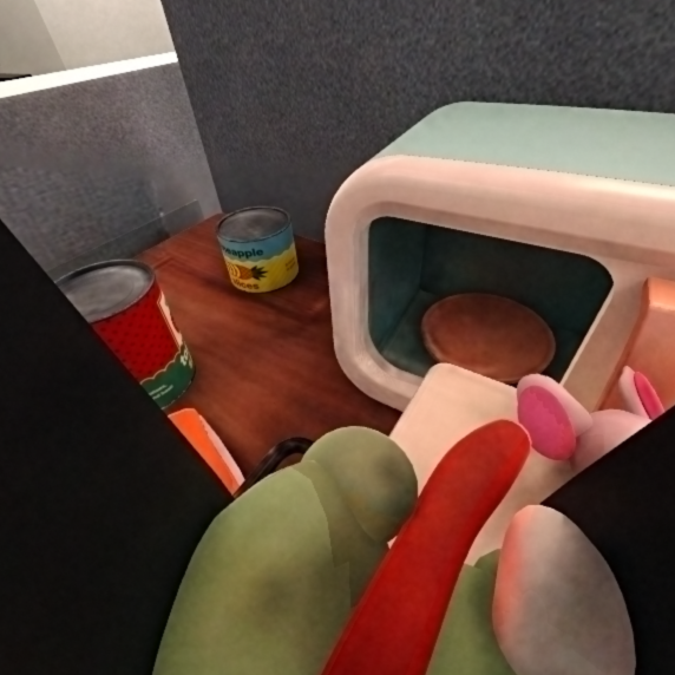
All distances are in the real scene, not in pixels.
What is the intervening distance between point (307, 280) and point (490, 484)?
30.9cm

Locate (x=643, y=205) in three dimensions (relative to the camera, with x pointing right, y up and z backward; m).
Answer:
(0.088, 0.038, -0.104)

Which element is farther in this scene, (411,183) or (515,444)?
(411,183)

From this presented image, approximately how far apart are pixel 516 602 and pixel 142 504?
0.040 meters

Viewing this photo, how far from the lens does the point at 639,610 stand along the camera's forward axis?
3.7 cm

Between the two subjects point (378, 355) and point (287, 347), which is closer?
point (378, 355)

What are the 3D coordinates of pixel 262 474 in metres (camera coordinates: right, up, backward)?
(-0.033, -0.060, -0.168)

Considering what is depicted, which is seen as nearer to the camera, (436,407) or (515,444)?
(515,444)

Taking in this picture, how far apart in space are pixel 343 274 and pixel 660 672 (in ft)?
0.511

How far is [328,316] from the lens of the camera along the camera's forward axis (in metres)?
0.308

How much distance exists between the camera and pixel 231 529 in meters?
0.042

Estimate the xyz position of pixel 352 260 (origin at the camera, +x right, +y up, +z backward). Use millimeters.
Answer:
(7, 35, -168)

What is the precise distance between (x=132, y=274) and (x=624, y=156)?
247mm

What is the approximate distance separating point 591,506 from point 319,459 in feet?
0.113

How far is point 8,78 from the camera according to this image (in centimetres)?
124.7

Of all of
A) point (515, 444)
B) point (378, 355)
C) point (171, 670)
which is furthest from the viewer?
point (378, 355)

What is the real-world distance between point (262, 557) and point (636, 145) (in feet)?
0.568

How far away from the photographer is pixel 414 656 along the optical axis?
35 mm

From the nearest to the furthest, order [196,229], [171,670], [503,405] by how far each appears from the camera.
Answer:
[171,670]
[503,405]
[196,229]

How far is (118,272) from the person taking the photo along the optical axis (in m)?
0.234

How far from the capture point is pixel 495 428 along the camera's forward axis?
2.54 inches

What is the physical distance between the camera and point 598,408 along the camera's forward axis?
13.6 cm

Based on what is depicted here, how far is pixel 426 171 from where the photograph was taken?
13.0cm
